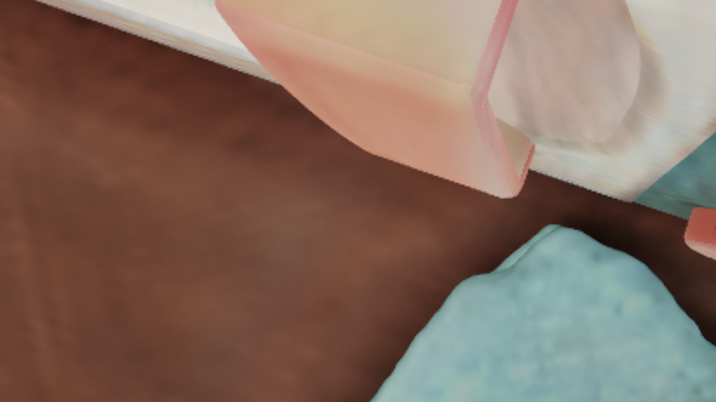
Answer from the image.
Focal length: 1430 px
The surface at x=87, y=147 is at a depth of 23 centimetres.
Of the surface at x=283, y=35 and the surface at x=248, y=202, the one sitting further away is the surface at x=248, y=202.
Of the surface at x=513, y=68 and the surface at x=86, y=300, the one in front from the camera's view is the surface at x=513, y=68.
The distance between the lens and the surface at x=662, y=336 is 21 centimetres.
